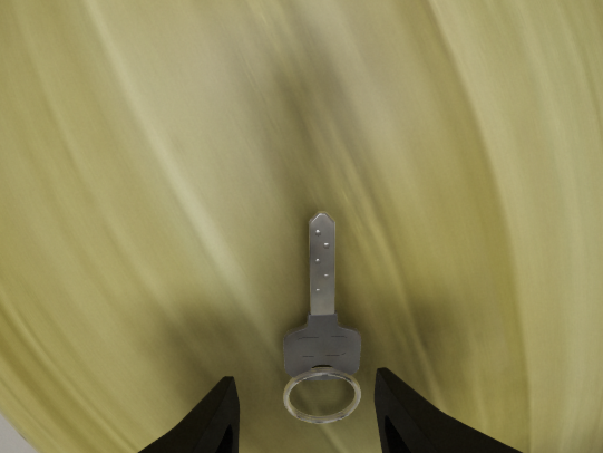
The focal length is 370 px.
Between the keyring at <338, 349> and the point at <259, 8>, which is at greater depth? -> The keyring at <338, 349>.
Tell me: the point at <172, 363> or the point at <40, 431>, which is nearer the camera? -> The point at <172, 363>.
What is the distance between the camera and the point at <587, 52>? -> 8.8 centimeters.
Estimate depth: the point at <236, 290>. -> 11.4 centimeters.
